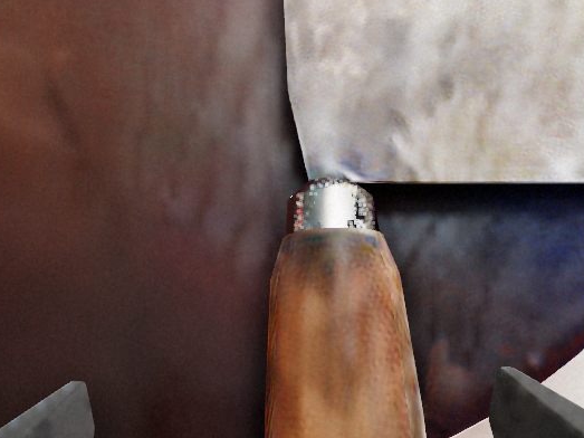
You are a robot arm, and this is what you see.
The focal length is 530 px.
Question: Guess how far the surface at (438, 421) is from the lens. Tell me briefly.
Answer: The depth is 134 mm.

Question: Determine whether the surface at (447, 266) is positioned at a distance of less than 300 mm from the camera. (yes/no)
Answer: yes

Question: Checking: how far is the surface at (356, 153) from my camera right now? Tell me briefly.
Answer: It's about 138 mm away.

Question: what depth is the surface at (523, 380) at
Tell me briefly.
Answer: Depth: 98 mm.

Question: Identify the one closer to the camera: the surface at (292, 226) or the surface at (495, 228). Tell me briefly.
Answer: The surface at (292, 226), it seems.

